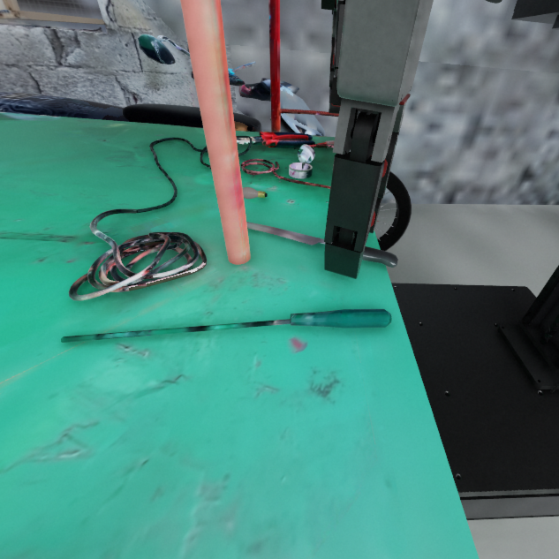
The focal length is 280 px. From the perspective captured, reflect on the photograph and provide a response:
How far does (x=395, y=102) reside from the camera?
164 millimetres

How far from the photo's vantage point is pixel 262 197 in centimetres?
48.4

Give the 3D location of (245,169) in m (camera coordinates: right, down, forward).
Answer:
(-0.060, -0.242, 0.573)

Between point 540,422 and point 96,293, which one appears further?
point 540,422

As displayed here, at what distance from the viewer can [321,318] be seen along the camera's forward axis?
0.27 metres

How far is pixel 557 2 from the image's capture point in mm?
239

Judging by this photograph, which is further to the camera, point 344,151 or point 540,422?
point 540,422

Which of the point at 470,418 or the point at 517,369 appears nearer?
the point at 470,418

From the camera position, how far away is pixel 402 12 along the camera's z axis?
12.9 cm

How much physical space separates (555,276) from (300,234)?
0.62 meters

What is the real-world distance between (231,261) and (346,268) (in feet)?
0.48

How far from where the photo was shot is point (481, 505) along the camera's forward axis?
1.723 ft

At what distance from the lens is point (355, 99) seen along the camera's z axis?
0.585 ft

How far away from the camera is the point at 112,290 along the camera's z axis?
319mm

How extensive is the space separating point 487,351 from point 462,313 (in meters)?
0.12

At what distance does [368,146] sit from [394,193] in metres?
1.23

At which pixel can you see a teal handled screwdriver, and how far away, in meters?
(374, 319), 0.266 meters

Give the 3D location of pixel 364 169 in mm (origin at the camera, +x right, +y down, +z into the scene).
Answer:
(73, -94, 208)
